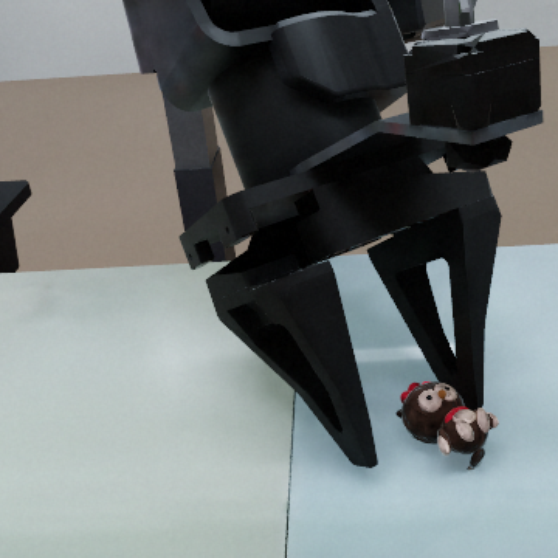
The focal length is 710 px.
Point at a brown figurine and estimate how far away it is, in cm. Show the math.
Location: (430, 409)
Endpoints: (401, 395), (485, 443)
Size in pixels = sqrt((485 - 401)^2 + (443 - 395)^2) = 97 px
Actual size: about 3.6 cm
Distance = focal length * actual size / size in pixels = 710 * 3.6 / 97 = 26.4 cm
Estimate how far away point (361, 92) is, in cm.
23.6
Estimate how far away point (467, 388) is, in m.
0.269
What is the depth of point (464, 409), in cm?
25.0
